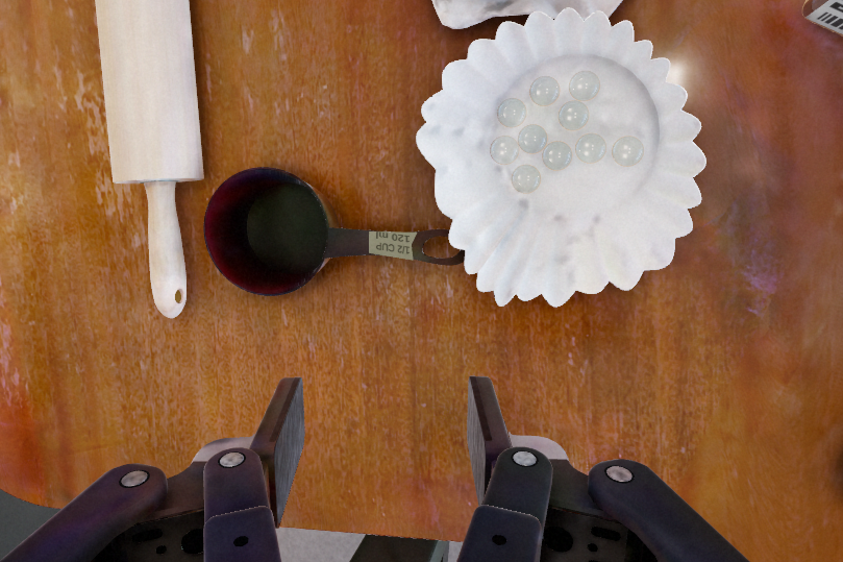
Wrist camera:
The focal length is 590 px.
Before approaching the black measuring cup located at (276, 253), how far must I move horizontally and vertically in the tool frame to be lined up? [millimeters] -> left: 85 millimeters, down: 20 millimeters
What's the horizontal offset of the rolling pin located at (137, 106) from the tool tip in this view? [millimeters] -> left: 163 millimeters
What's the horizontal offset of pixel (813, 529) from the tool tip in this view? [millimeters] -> right: 243 millimeters
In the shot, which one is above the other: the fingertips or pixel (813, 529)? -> the fingertips
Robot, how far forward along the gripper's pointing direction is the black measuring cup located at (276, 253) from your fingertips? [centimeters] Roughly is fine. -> roughly 24 centimeters
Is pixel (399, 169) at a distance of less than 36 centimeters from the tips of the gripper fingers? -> yes
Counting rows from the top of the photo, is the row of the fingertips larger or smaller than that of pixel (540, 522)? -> smaller
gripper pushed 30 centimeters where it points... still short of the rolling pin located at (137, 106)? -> no
